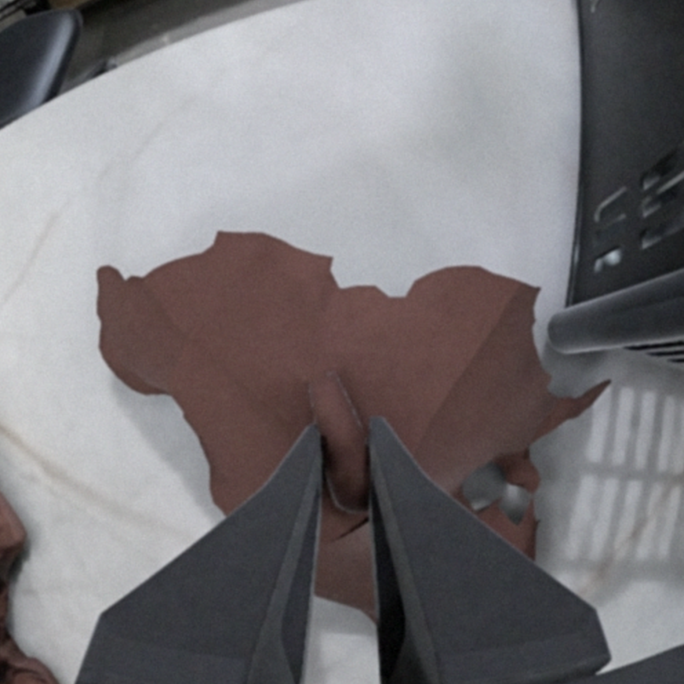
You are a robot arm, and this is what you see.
<question>Given the black chair seen at (25, 72) and the spot at (578, 221), return the one closer to the camera.
(A) the black chair seen at (25, 72)
(B) the spot at (578, 221)</question>
<answer>B</answer>
<question>how far apart the black chair seen at (25, 72) and the spot at (164, 475)
(A) 0.74 m
(B) 1.13 m
(C) 1.74 m</question>
<answer>B</answer>
<question>From the camera's point of view, is the spot at (407, 251) or the spot at (357, 577) farther away?
(A) the spot at (407, 251)
(B) the spot at (357, 577)</question>
<answer>A</answer>
<question>I'm wondering how far the spot at (357, 577) is from the spot at (541, 310).
(A) 0.15 m
(B) 0.07 m</question>
<answer>A</answer>
<question>Which is closer to where the photo was taken from, the spot at (6, 266) or the spot at (646, 64)?
(A) the spot at (6, 266)
(B) the spot at (646, 64)</question>
<answer>B</answer>
<question>I want to know how far the spot at (164, 475) is from the camera.
(A) 2.07 m
(B) 0.95 m
(C) 0.20 m
(D) 0.44 m</question>
<answer>C</answer>
<question>Give the depth of the spot at (541, 310) relative to the camera.
(A) 0.21 m
(B) 0.36 m</question>
<answer>A</answer>
<question>If I drew a straight line from the spot at (407, 251) to the spot at (6, 266), how long would it be?
(A) 0.70 m
(B) 0.40 m
(C) 0.22 m</question>
<answer>C</answer>
